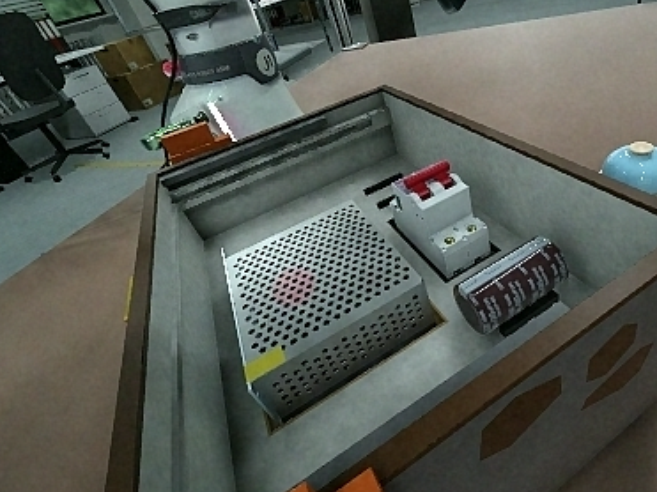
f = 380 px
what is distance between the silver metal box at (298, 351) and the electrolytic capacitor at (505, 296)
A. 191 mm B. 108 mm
B. 108 mm

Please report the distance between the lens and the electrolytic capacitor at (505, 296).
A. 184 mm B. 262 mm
A. 184 mm

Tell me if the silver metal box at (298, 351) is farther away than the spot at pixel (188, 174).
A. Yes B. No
B. No

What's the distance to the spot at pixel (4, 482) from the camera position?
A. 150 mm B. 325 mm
B. 325 mm

